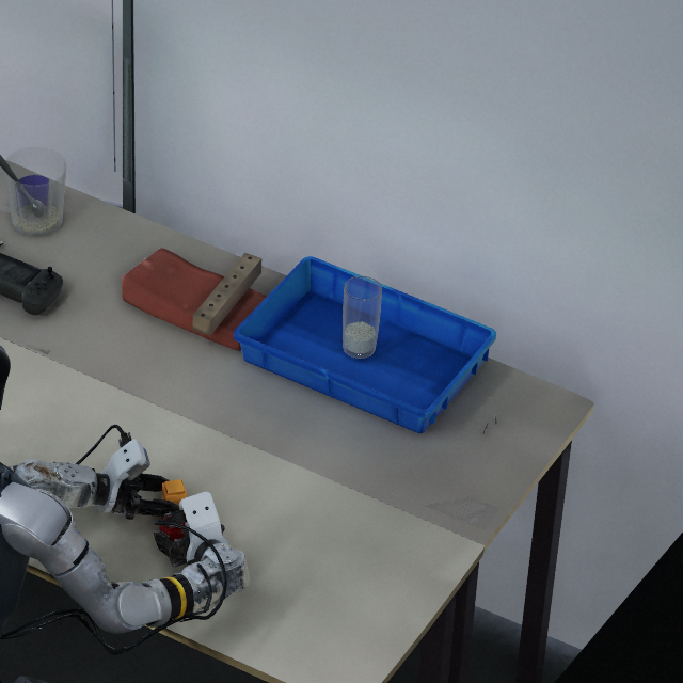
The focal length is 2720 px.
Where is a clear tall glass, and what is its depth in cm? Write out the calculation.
Position in the image: (361, 330)
Edges: (359, 358), (363, 276)
Size in the image = √((363 − 359)² + (358 − 276)²) = 82 px
True size ≈ 13.6 cm
Depth = focal length × true size / size in the image = 2720 × 13.6 / 82 = 451.1 cm
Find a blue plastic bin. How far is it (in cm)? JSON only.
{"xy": [298, 339], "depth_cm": 445.0}
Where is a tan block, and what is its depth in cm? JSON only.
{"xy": [216, 313], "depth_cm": 438.2}
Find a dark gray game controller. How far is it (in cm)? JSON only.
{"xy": [22, 281], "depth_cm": 448.7}
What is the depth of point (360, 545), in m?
4.10
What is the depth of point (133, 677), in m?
4.92
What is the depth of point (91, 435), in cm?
425.8
